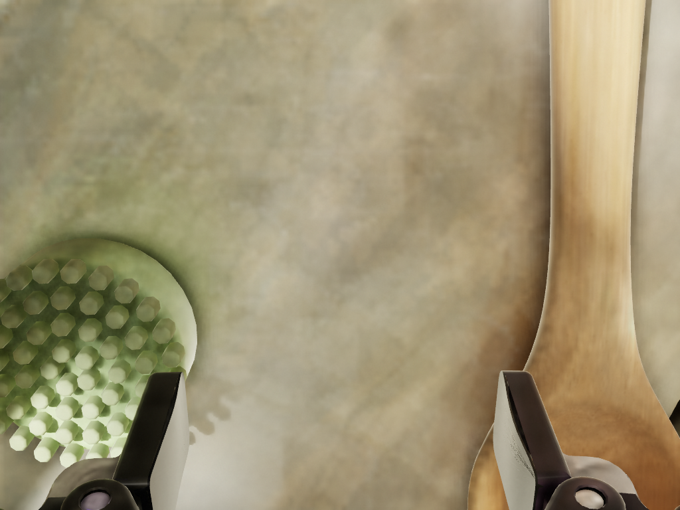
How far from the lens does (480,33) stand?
20.8 centimetres

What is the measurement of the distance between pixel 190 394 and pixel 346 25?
0.402ft

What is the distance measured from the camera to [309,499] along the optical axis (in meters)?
0.259

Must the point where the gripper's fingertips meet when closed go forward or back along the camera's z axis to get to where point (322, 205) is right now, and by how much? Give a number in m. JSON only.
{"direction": "forward", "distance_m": 0.039}

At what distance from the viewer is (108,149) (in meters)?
0.220

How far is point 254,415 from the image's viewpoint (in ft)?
0.816

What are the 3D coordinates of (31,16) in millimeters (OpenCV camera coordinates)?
(-82, -64, 208)

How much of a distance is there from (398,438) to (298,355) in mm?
43

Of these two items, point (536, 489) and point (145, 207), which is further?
point (145, 207)

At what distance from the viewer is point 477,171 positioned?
0.221 meters

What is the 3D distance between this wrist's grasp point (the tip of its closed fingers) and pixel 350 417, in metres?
0.066

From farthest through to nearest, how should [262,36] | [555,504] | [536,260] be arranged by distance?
[536,260] → [262,36] → [555,504]

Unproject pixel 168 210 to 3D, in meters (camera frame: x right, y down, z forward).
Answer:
(-0.050, -0.013, 0.226)

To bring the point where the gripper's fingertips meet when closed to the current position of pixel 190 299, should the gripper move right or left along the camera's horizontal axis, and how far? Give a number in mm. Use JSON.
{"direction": "left", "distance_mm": 45}

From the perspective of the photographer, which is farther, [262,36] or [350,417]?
[350,417]

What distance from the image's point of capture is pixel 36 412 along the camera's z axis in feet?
0.720

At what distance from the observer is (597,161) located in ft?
0.640

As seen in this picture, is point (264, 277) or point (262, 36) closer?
point (262, 36)

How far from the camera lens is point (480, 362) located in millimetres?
242

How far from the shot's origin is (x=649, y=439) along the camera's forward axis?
0.742 feet

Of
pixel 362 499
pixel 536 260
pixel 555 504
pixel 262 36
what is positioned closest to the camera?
pixel 555 504

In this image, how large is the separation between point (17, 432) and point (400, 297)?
0.116m

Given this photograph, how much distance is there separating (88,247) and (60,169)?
0.025 metres

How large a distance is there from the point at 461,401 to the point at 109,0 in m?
0.156

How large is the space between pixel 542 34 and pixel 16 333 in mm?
164

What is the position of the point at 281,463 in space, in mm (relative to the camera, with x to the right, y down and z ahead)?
(-19, 68, 255)

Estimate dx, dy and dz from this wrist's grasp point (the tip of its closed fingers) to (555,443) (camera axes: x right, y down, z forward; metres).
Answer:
(0.041, 0.005, -0.037)
